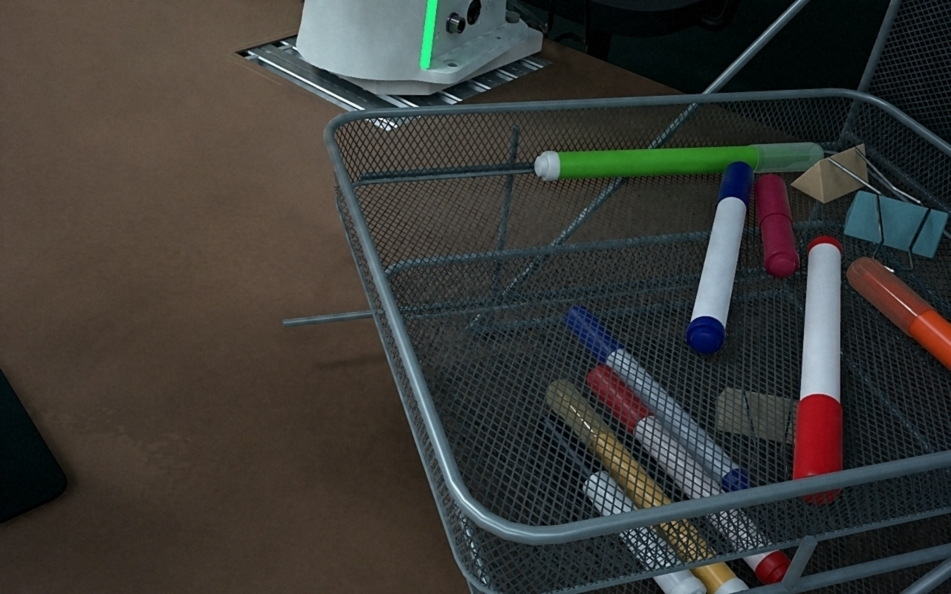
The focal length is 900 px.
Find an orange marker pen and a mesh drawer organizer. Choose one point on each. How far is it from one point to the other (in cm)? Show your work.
Orange marker pen: at (878, 285), depth ≈ 38.5 cm
Mesh drawer organizer: at (883, 471), depth ≈ 26.3 cm
Difference in the image plane ≈ 7.7 cm
Depth difference = 38.5 − 26.3 = 12.2 cm
Straight-line distance = √(difference in the image plane² + depth difference²) = √(7.7² + 12.2²) = 14.4 cm
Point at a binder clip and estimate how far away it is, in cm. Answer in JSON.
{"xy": [902, 235], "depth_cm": 43.1}
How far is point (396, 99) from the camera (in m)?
0.789
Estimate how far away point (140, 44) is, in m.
0.816
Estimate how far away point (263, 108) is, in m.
0.740
